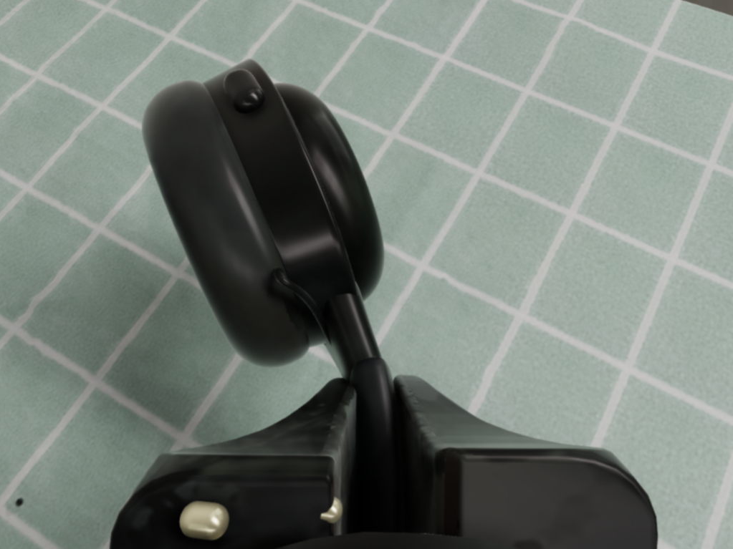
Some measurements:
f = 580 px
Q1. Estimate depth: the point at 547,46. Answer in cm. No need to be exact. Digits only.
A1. 26

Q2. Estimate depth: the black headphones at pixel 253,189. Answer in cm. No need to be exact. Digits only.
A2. 11

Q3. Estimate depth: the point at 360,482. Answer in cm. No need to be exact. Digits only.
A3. 11

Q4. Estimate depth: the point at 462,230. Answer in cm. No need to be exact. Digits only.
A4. 22

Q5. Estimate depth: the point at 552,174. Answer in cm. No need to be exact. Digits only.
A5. 23

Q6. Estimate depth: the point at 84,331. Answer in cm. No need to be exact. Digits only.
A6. 21

